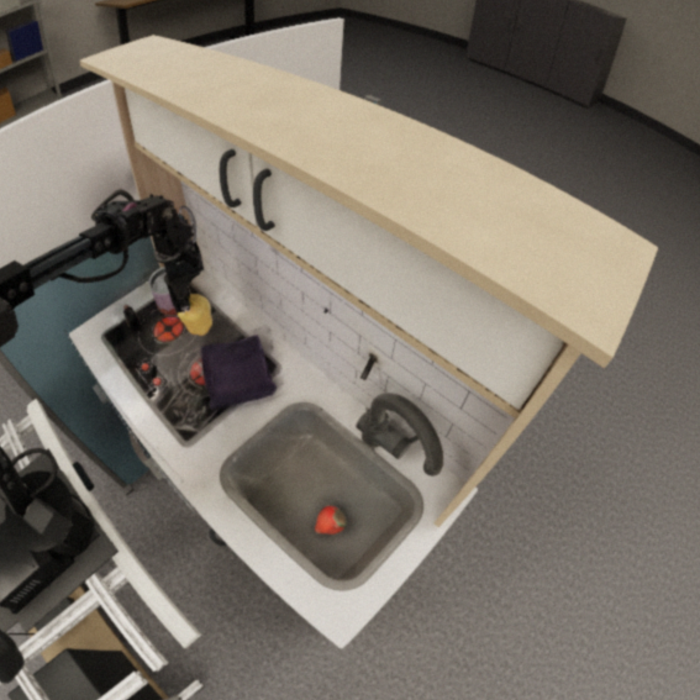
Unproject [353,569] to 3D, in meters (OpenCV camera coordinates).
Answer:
(0.001, 0.289, 0.538)

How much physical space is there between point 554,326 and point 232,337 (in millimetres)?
578

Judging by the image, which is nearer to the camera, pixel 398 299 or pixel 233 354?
pixel 398 299

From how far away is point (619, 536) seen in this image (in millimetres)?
1091

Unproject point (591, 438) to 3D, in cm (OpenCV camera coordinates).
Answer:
(78.3, 30.8, 129.1)

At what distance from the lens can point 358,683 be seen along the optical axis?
0.881 metres

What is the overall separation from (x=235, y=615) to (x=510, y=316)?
1066 millimetres

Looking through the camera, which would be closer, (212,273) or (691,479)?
(212,273)

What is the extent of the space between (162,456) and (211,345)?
0.615 ft

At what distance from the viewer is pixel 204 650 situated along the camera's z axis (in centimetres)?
90.5

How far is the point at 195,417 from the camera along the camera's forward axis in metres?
0.606

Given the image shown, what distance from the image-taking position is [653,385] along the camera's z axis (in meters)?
1.414

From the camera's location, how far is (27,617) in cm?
41.8

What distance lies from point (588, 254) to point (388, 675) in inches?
43.09

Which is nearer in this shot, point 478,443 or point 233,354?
point 478,443

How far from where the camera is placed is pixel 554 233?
8.65 inches

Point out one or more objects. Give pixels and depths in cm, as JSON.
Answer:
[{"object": "purple cloth", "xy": [250, 382], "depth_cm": 62.9}, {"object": "yellow bell pepper", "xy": [203, 309], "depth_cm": 62.1}]

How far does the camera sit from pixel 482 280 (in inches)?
7.88
